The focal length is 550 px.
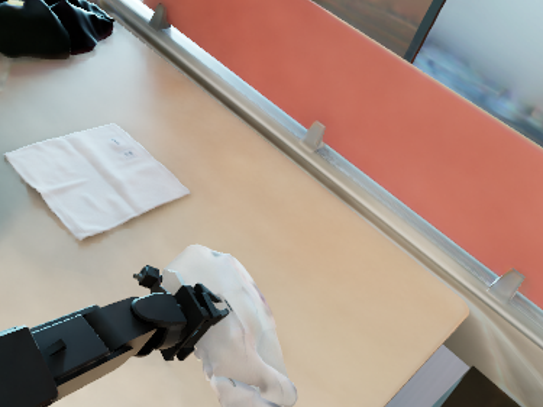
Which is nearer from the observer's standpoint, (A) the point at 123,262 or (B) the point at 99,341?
(B) the point at 99,341

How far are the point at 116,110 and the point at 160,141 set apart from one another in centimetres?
15.5

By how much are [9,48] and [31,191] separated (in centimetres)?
54.3

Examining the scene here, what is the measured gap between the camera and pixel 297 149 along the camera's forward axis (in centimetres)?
153.0

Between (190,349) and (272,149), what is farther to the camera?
(272,149)

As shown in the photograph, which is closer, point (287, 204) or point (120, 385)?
point (120, 385)

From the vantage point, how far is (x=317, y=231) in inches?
53.16

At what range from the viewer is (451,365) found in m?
2.183

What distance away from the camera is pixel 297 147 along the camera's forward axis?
1.532 m

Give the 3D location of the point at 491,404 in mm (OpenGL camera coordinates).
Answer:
(505, -463, -1292)

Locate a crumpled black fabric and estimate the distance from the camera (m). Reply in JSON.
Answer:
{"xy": [36, 39], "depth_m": 1.500}

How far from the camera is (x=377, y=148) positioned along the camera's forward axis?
1.409 meters

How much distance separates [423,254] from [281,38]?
674 mm

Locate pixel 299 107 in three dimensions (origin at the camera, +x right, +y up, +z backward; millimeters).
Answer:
(75, 263, -1527)

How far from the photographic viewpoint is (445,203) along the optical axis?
4.386 ft

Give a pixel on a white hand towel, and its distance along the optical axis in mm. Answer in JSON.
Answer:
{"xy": [100, 164], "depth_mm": 1264}

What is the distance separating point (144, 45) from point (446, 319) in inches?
47.97

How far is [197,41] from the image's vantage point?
1.697m

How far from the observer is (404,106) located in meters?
1.322
